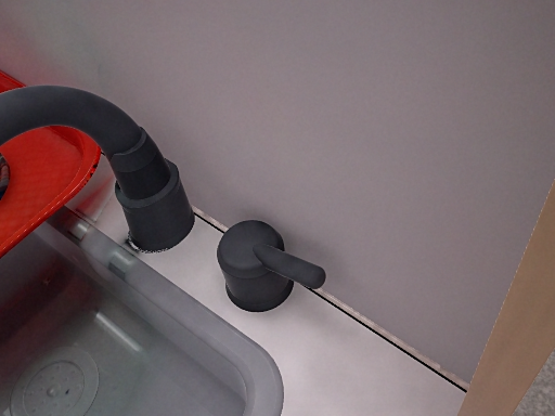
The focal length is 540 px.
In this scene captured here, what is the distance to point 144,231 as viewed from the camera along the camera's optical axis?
0.342m

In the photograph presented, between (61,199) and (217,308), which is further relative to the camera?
(61,199)

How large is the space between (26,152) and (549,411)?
94.5 cm

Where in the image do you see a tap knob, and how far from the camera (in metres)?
[273,277], 0.298 metres

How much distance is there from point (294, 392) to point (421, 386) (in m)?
0.065

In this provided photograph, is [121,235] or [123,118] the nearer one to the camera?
[123,118]

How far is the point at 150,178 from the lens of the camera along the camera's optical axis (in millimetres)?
317

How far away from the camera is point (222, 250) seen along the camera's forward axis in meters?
0.296

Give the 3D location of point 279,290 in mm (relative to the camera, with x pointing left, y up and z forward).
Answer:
(-1, -47, 311)

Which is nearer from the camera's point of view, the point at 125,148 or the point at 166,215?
the point at 125,148

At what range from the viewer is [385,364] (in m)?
0.289

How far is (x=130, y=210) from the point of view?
1.075 feet

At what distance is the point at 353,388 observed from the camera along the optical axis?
0.928 feet

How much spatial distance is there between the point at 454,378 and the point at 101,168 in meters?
0.285

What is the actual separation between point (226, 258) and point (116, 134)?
8.9 centimetres

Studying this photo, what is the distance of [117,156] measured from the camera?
303 millimetres

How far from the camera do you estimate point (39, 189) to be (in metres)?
0.395

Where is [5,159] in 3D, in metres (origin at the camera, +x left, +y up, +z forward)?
(0.206, 0.037, 0.413)
